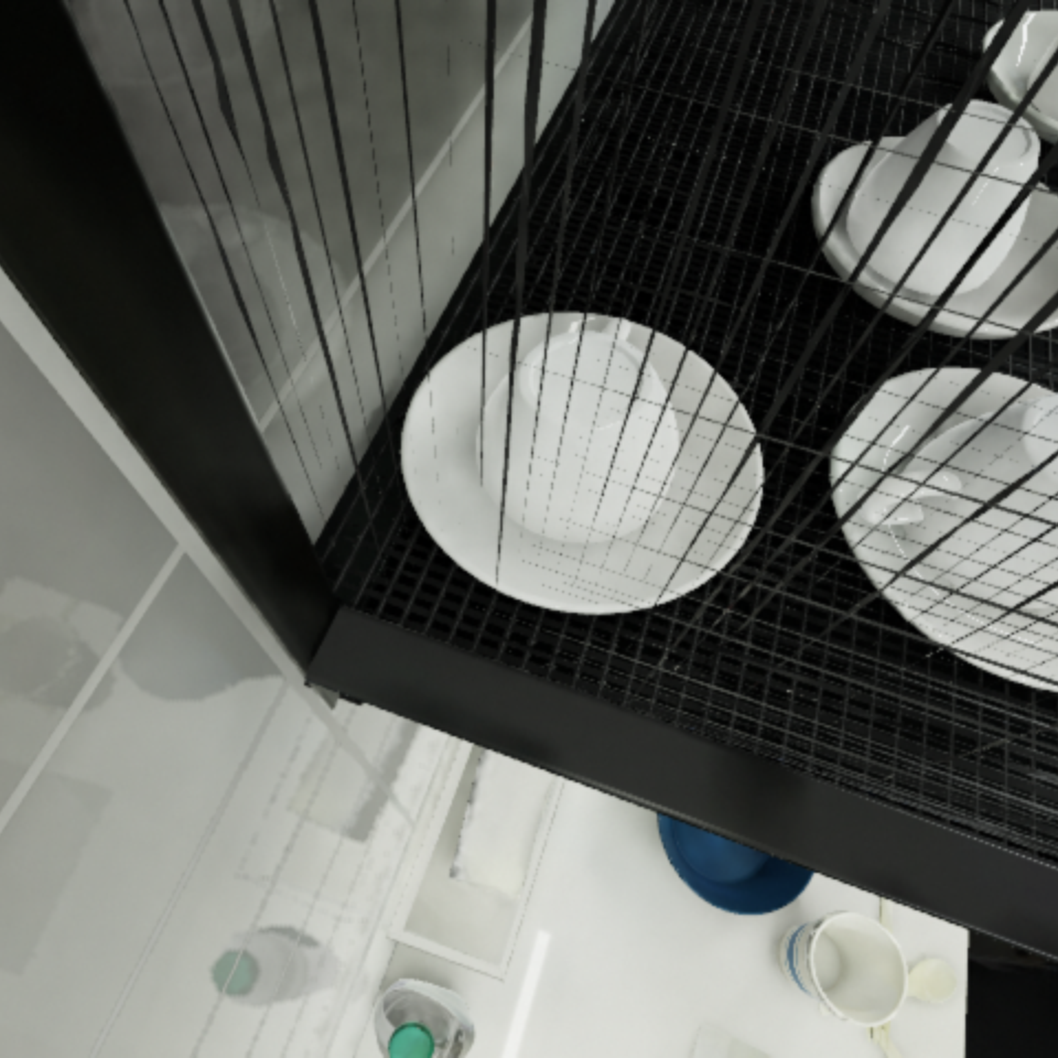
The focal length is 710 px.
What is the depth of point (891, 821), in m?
0.197
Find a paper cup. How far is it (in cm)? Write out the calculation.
Position in the image: (867, 970)
Endpoints: (817, 927), (899, 1009)
Apparent size = √((899 - 817)² + (1009 - 927)²) = 116 px
True size ≈ 11.8 cm
Distance = focal length · true size / apparent size = 710 · 11.8 / 116 = 72.2 cm
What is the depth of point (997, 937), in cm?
18.5
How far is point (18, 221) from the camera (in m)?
0.078
